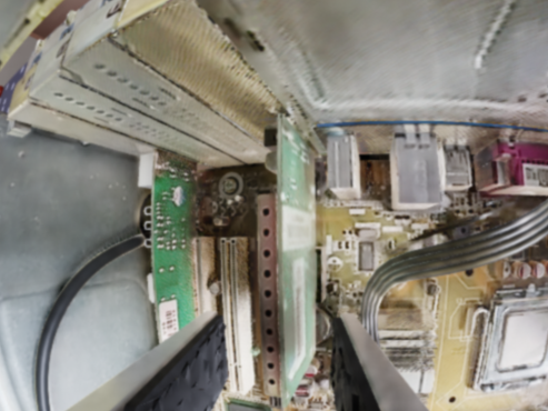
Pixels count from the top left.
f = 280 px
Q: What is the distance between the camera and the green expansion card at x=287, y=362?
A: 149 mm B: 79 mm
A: B
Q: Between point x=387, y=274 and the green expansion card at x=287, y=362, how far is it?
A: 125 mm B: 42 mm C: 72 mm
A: B
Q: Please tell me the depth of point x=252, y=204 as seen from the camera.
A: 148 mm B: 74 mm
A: A
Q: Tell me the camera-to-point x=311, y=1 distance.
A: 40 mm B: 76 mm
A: A
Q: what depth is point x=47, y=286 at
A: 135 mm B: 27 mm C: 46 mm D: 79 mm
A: D
